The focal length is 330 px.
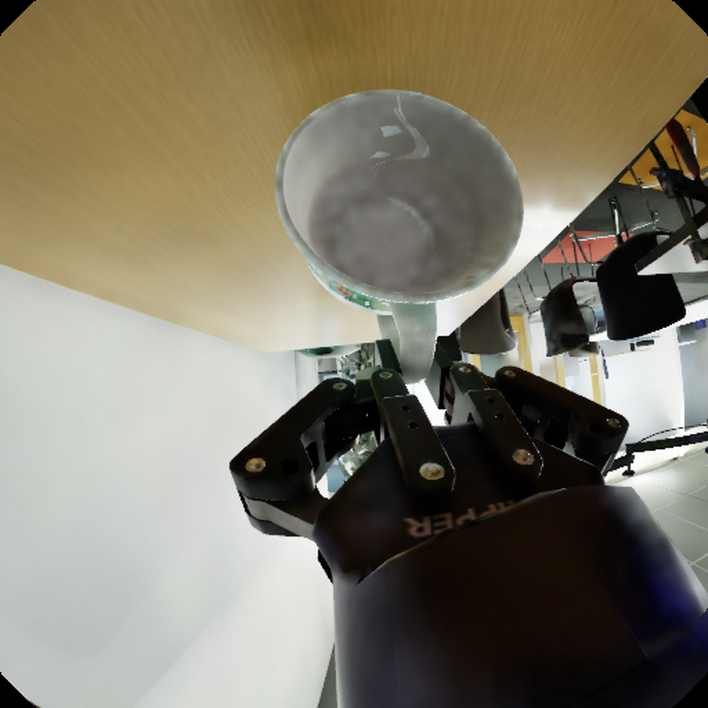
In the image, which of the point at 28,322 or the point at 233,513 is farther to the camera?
the point at 233,513

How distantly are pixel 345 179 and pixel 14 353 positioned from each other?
0.482 meters

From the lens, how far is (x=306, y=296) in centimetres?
62.4

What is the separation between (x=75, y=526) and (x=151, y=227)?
0.463 meters

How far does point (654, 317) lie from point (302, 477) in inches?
51.37

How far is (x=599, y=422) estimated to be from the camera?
0.087 meters

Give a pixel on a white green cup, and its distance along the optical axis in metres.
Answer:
(414, 210), 0.215 metres

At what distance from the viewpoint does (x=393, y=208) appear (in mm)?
215

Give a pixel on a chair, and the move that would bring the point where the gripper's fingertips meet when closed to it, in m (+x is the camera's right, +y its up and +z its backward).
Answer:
(660,296), offset (1.044, 0.202, -0.607)

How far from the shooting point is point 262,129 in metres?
0.192

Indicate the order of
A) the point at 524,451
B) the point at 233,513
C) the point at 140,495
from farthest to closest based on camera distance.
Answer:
the point at 233,513 → the point at 140,495 → the point at 524,451

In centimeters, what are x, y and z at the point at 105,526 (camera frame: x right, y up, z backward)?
(-42.8, -29.7, -39.6)

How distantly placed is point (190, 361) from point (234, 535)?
54.2cm

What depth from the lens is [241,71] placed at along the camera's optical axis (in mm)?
136

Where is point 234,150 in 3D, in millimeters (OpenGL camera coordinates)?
(-93, 158, -209)

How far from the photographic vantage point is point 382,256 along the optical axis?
21.4cm

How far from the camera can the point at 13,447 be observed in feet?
0.837

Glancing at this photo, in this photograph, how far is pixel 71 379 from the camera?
1.271 ft

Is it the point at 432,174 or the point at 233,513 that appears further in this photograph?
the point at 233,513
